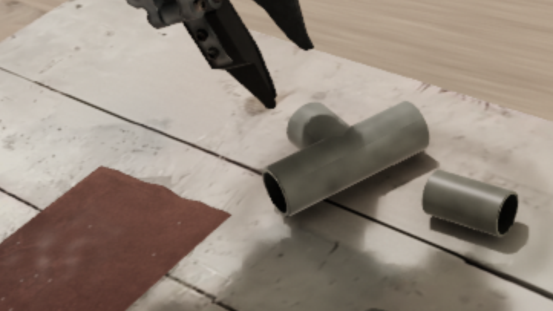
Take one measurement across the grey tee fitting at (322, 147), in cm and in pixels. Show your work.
True span ≈ 8.3 cm
Edges: (262, 177), (411, 103)
Span in the image = sqrt((411 - 262)^2 + (177 - 103)^2) = 166 px
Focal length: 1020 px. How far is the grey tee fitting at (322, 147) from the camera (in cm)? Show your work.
Depth = focal length * true span / span in the image = 1020 * 8.3 / 166 = 51.0 cm
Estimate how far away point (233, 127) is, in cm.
56.6
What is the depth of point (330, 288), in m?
0.454
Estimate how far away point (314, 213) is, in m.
0.496
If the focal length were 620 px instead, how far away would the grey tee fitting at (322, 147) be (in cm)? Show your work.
Depth = focal length * true span / span in the image = 620 * 8.3 / 166 = 31.0 cm
